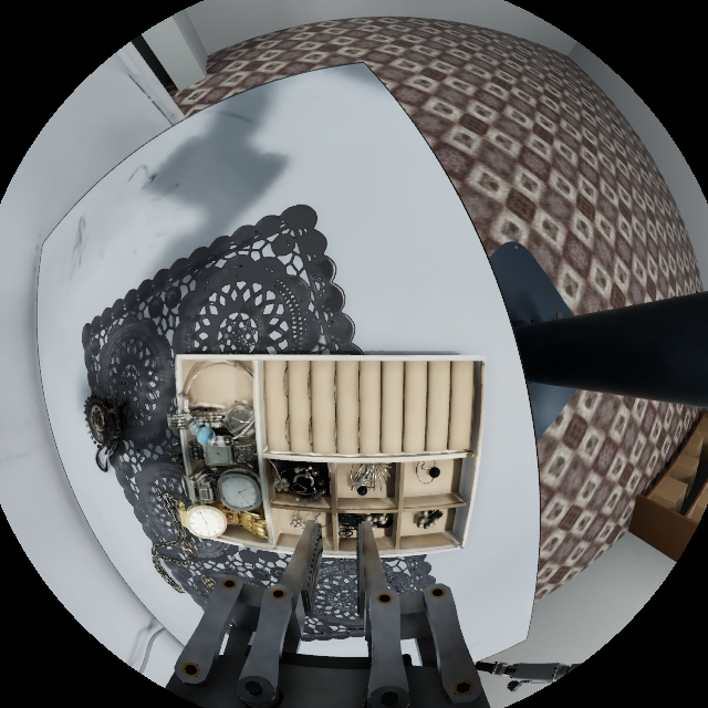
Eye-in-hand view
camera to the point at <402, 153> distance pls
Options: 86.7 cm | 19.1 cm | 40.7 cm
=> 19.1 cm
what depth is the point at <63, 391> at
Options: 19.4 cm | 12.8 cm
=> 19.4 cm
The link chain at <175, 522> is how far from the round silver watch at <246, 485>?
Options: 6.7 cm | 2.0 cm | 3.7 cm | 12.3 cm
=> 12.3 cm
